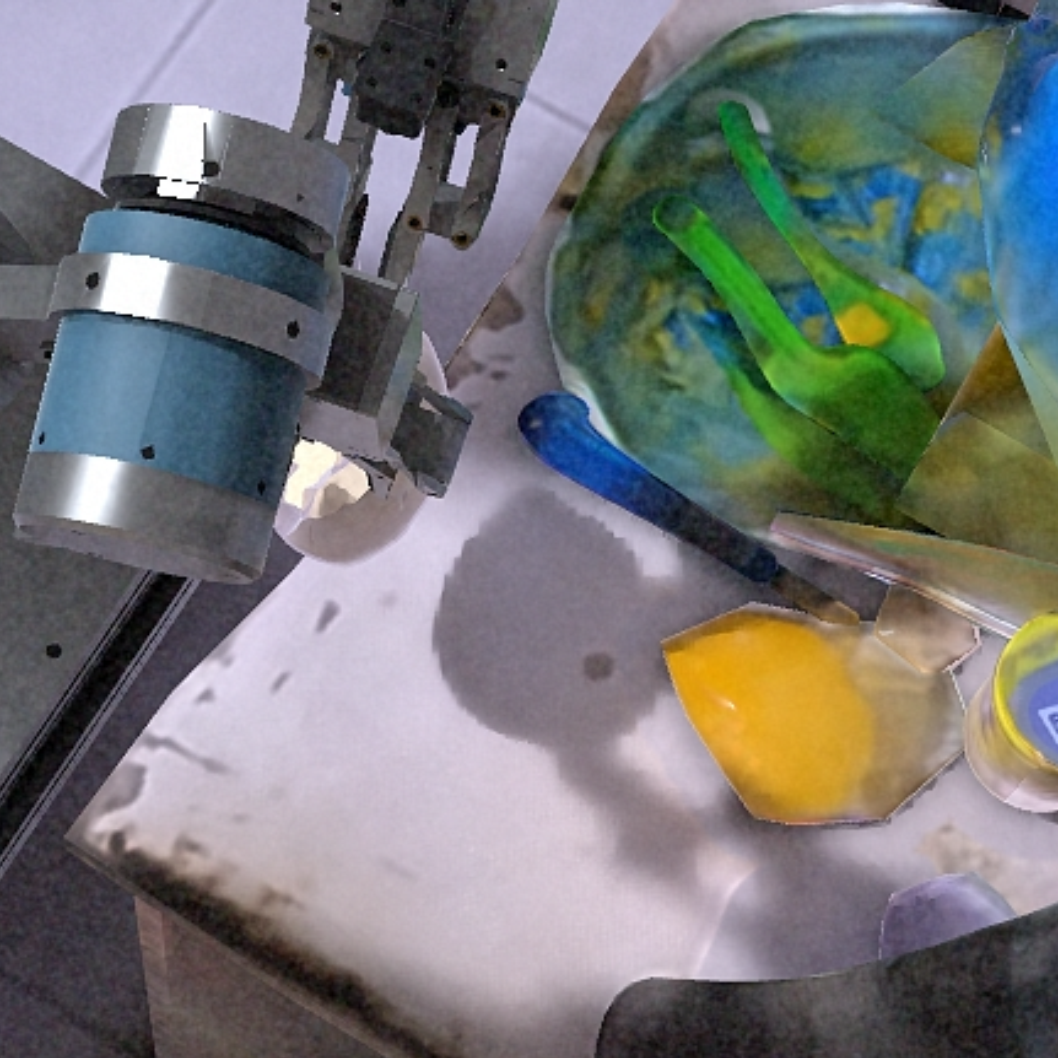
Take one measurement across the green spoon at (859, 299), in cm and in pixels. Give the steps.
Real size ~ 15.7 cm
Edge pixels: (726, 144), (934, 386)
Size in pixels = sqrt((934 - 726)**2 + (386 - 144)**2) = 319 px
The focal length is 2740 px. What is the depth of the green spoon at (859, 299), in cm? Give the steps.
Distance from the camera = focal length * real size / size in pixels = 2740 * 15.7 / 319 = 134.9 cm
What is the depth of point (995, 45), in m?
1.342
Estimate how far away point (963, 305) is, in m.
1.367
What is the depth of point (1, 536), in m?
1.672
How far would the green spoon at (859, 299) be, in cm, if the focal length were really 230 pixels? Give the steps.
Distance from the camera = focal length * real size / size in pixels = 230 * 15.7 / 319 = 11.3 cm
